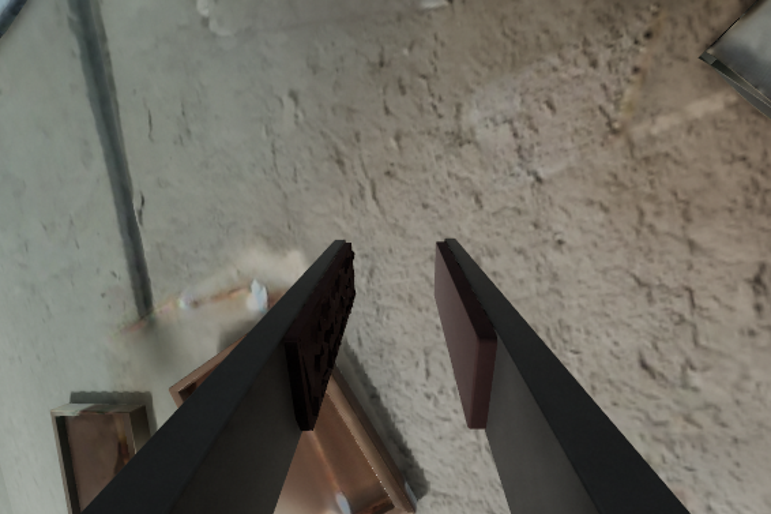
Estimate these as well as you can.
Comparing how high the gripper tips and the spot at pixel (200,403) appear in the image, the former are higher.
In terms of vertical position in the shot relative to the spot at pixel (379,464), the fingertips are further up.
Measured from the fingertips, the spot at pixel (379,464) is 19 centimetres away.
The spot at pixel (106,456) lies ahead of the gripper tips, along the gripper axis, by 13 centimetres.
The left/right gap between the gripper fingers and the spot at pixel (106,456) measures 32 centimetres to the left.
